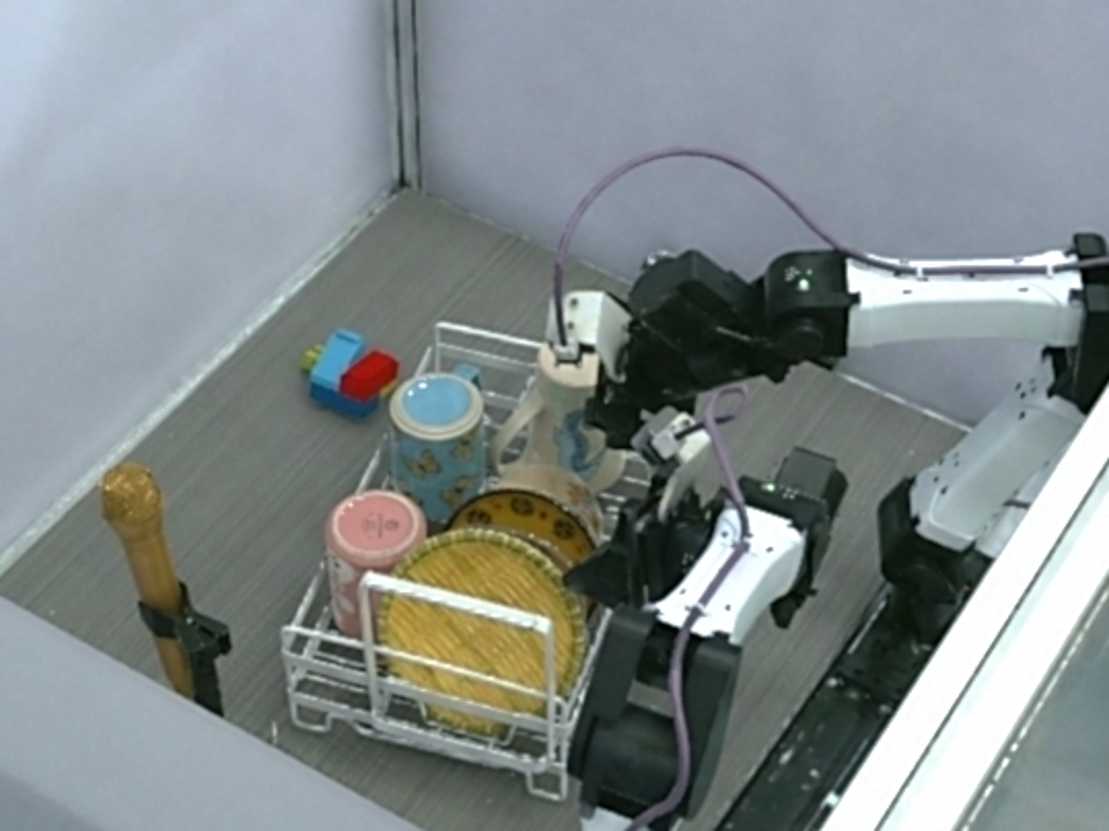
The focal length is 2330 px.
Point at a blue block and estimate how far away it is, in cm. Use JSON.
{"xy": [342, 348], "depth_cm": 232.1}
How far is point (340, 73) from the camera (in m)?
2.429
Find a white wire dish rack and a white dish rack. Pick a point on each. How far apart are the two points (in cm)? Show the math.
White wire dish rack: at (315, 665), depth ≈ 198.0 cm
White dish rack: at (410, 591), depth ≈ 182.9 cm
Difference in the image plane ≈ 11.3 cm
Depth difference = 198.0 - 182.9 = 15.1 cm
Straight-line distance = √(difference in the image plane² + depth difference²) = √(11.3² + 15.1²) = 18.9 cm
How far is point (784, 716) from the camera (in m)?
2.073
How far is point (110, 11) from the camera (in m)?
2.044
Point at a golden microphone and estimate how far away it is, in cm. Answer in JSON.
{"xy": [128, 509], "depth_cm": 180.4}
